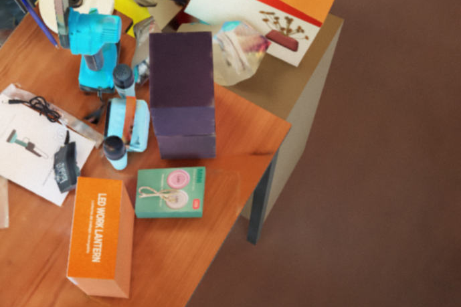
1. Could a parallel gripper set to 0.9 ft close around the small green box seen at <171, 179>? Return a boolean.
True
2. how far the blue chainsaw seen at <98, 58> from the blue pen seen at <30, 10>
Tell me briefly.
Roughly 0.6 ft in a straight line.
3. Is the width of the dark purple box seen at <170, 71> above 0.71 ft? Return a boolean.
False
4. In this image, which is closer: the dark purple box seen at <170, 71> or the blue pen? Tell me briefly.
It looks like the dark purple box is nearer.
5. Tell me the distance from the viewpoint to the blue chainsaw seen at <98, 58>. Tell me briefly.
Close to 5.2 ft.
